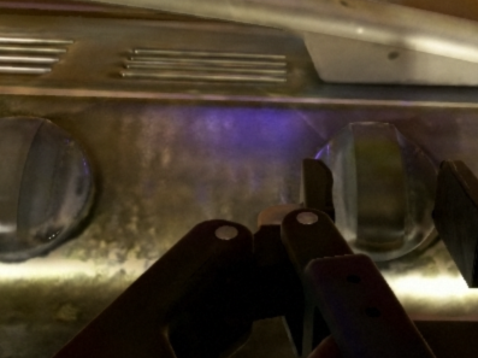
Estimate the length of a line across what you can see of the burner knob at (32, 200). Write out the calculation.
Physical size ~ 4.9 cm
Opposite edges: (32, 116), (32, 257)
Size in pixels = 257 - 116 = 141 px
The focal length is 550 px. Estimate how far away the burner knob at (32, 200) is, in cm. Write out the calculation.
Depth = focal length * physical size / size in pixels = 550 * 4.9 / 141 = 19.1 cm
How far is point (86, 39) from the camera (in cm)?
27.4
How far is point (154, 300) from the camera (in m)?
0.096
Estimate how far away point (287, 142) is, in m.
0.203
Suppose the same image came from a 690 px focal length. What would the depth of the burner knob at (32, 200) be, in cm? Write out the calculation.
Depth = focal length * physical size / size in pixels = 690 * 4.9 / 141 = 24.0 cm
